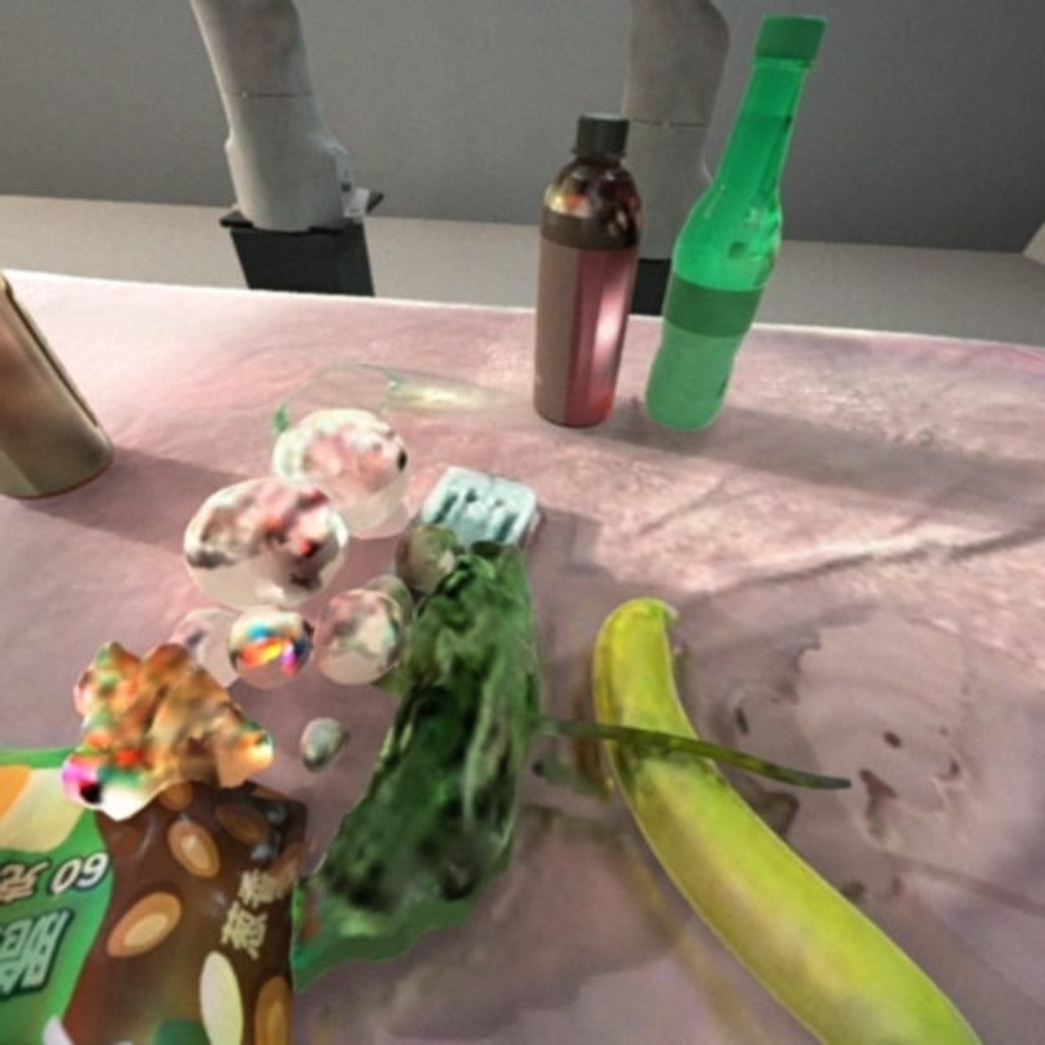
How wide should I open the fingers to get around the brown bottle located at (580,252)?
Answer: About 6.2 centimeters.
What's the depth of the green soda bottle located at (711,332) in this frame?
Answer: About 33.0 centimeters.
Distance of the flower bouquet located at (180,712) relative to the green soda bottle located at (711,332)?
Answer: About 34.6 centimeters.
How much is the distance from the brown bottle located at (580,252) to the yellow banana located at (735,897)?
Answer: About 31.2 centimeters.
